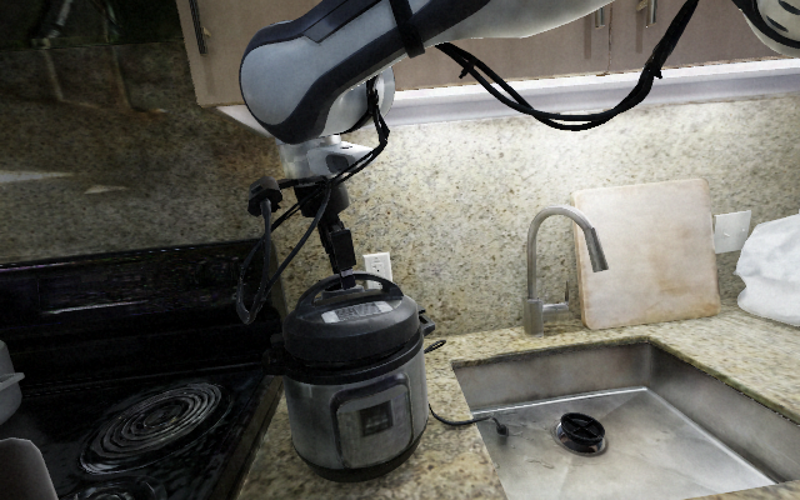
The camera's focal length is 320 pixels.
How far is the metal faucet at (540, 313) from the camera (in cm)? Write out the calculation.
Real size ~ 10.5 cm
Endpoints: (540, 299), (540, 337)
Size in the image = 337 - 299 = 38 px
Distance from the camera = focal length * real size / size in the image = 320 * 10.5 / 38 = 88.4 cm
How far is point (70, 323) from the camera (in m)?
0.70
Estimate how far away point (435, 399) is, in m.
0.65
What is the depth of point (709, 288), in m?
0.86
